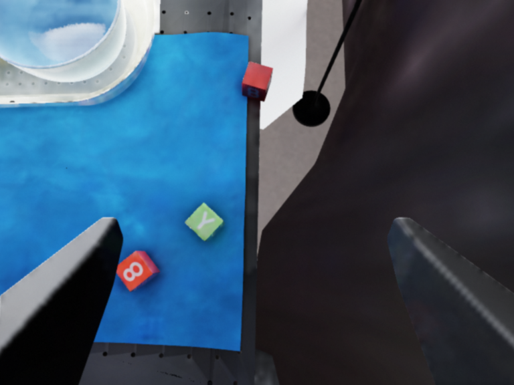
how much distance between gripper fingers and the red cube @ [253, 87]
11.7 inches from the fingertips.
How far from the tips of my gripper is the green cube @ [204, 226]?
9.4 inches.
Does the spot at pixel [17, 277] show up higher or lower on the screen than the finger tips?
In the picture, the spot at pixel [17, 277] appears lower than the finger tips.
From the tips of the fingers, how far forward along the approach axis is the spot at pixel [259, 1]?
Approx. 16.4 inches.
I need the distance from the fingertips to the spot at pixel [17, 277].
About 14.5 inches.
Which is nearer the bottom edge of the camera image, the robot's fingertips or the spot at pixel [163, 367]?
The spot at pixel [163, 367] is nearer the bottom of the camera image than the robot's fingertips.
